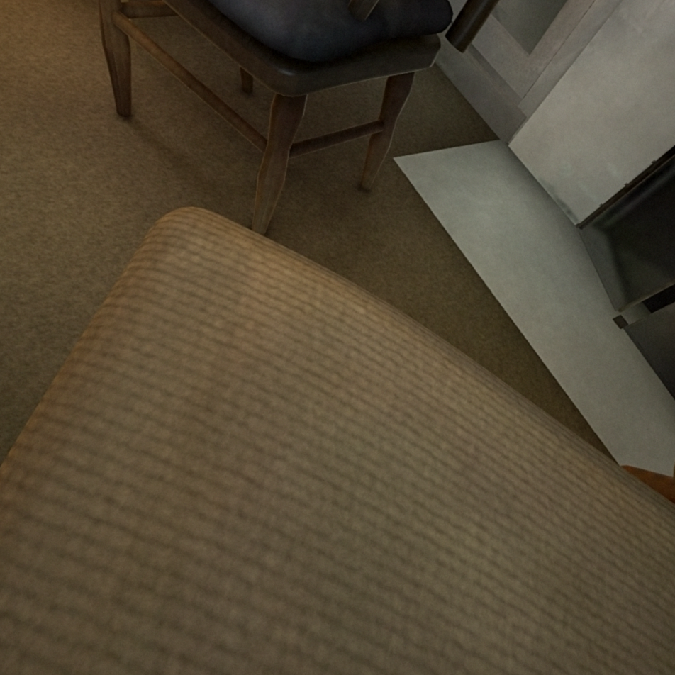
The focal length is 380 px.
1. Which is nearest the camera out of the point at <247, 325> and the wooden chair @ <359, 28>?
the point at <247, 325>
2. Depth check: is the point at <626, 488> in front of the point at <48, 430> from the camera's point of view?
nope
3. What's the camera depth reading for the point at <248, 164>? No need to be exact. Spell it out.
eighty-one centimetres
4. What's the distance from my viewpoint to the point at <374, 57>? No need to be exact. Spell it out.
fifty centimetres
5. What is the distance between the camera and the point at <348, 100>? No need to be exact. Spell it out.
one hundred two centimetres
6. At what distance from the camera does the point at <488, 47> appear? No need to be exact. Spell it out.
one hundred thirteen centimetres
